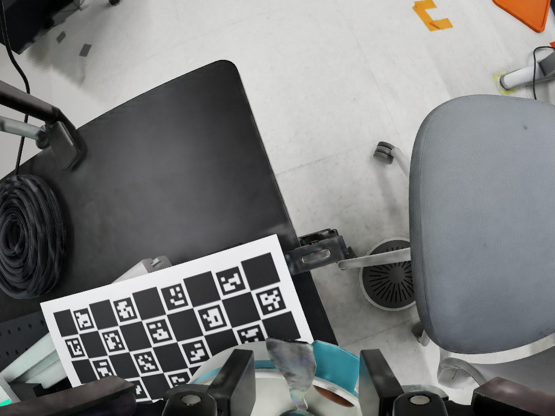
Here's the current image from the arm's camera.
Which lies nearer to the arm's fingertips, the surface at (336, 381) or the surface at (238, 99)?

The surface at (336, 381)

Is the surface at (144, 134) inside 41 cm of the manipulator's finger tips?

Yes

